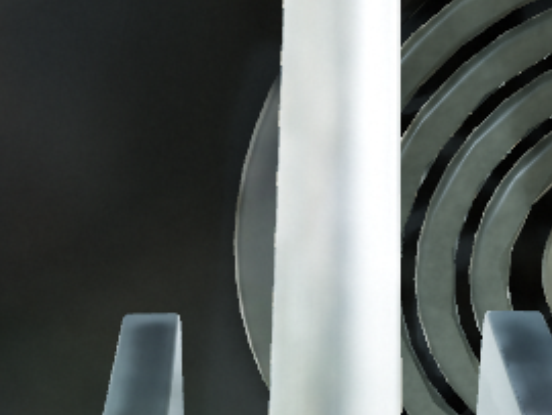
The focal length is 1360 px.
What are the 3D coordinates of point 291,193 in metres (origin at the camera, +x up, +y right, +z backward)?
(0.002, 0.002, -0.223)

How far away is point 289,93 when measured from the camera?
22.0 cm

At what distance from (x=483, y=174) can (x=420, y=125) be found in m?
0.017

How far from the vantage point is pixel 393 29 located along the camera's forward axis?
0.717 feet

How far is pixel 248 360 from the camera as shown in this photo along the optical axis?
31.0 cm

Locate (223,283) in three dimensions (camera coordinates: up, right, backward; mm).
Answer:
(-17, -12, -302)

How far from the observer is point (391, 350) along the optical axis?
22.6 cm

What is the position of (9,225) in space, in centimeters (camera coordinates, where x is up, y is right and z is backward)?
(-0.4, -5.8, -29.6)

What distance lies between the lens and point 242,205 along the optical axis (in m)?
0.291

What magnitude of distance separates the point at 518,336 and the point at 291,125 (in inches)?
2.76

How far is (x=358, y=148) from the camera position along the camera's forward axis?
0.224 metres

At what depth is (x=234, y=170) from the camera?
11.44 inches

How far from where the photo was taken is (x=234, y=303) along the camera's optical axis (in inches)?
11.97

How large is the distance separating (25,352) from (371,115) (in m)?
0.123

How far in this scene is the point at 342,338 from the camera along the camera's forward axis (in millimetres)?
229
